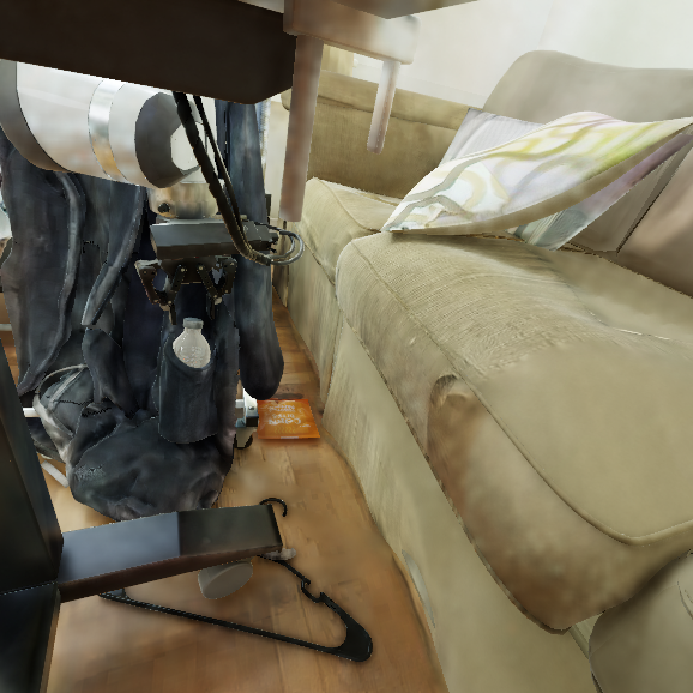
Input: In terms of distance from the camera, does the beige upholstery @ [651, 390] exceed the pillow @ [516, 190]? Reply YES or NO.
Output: NO
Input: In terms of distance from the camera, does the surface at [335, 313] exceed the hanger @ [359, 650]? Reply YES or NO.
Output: YES
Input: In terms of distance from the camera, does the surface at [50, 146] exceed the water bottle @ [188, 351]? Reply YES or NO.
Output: NO
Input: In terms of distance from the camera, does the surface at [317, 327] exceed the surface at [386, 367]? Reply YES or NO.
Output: YES
